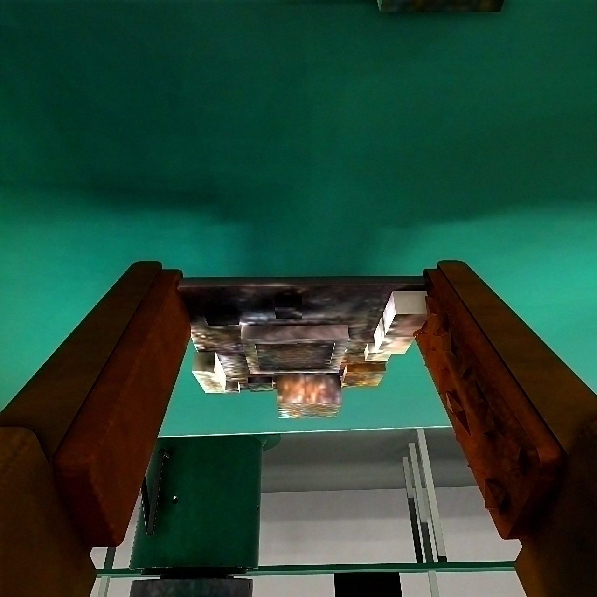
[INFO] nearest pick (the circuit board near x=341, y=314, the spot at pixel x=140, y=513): The circuit board near x=341, y=314
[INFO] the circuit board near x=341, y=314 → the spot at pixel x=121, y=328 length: 3.4 centimeters
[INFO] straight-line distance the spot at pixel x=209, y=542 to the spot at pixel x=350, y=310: 30.8 centimeters
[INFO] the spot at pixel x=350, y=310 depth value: 6.7 centimeters
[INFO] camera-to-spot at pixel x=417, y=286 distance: 6.1 centimeters
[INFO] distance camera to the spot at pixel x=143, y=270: 6.1 centimeters
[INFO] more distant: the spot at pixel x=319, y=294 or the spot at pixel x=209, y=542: The spot at pixel x=209, y=542
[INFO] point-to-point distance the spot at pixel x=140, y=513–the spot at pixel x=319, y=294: 35.0 centimeters
